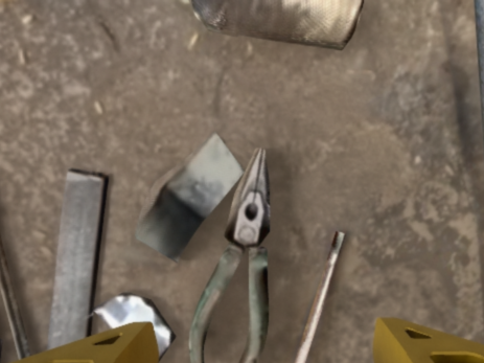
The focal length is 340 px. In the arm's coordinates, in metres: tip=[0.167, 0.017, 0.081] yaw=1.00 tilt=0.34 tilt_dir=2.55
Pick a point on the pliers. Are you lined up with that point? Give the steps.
Pliers: at (253, 191)
Going straight down, the gripper lands at: (269, 232)
Gap right in the picture ≈ -0.010 m
Gap up in the picture ≈ 0.027 m
Picture right, in the arm's axes = (cos(yaw), sin(yaw)) = (cos(1.00), sin(1.00)) = (0.540, 0.841)
Picture up, in the arm's axes = (-sin(yaw), cos(yaw)) = (-0.841, 0.540)
Move = gap right × picture right + gap up × picture up = -0.010 × (0.540, 0.841) + 0.027 × (-0.841, 0.540) = (-0.028, 0.006) m
Goal = tip + move = (0.167, 0.017) + (-0.028, 0.006) = (0.139, 0.023) m
Length of the move = √((-0.028)² + 0.006²) = 0.029 m
Lined up (within 0.02 m)? 0.029 ≥ 0.02, so no
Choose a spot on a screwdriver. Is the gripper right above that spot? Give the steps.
Screwdriver: at (328, 272)
Going straight down, the gripper lands at: (269, 232)
Gap right in the picture ≈ 0.042 m
Gap up in the picture ≈ -0.032 m
Picture right, in the arm's axes = (cos(yaw), sin(yaw)) = (cos(1.00), sin(1.00)) = (0.540, 0.841)
Picture up, in the arm's axes = (-sin(yaw), cos(yaw)) = (-0.841, 0.540)
Move = gap right × picture right + gap up × picture up = 0.042 × (0.540, 0.841) + (-0.032) × (-0.841, 0.540) = (0.050, 0.018) m
Goal = tip + move = (0.167, 0.017) + (0.050, 0.018) = (0.217, 0.035) m
Length of the move = √(0.050² + 0.018²) = 0.053 m
Lined up (within 0.02 m)? 0.053 ≥ 0.02, so no
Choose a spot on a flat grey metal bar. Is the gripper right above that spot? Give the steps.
Flat grey metal bar: at (79, 228)
Going straight down, the gripper lands at: (269, 232)
Gap right in the picture ≈ -0.134 m
Gap up in the picture ≈ 0.002 m
Picture right, in the arm's axes = (cos(yaw), sin(yaw)) = (cos(1.00), sin(1.00)) = (0.540, 0.841)
Picture up, in the arm's axes = (-sin(yaw), cos(yaw)) = (-0.841, 0.540)
Move = gap right × picture right + gap up × picture up = -0.134 × (0.540, 0.841) + 0.002 × (-0.841, 0.540) = (-0.074, -0.112) m
Goal = tip + move = (0.167, 0.017) + (-0.074, -0.112) = (0.093, -0.095) m
Length of the move = √((-0.074)² + (-0.112)²) = 0.134 m
Lined up (within 0.02 m)? 0.134 ≥ 0.02, so no
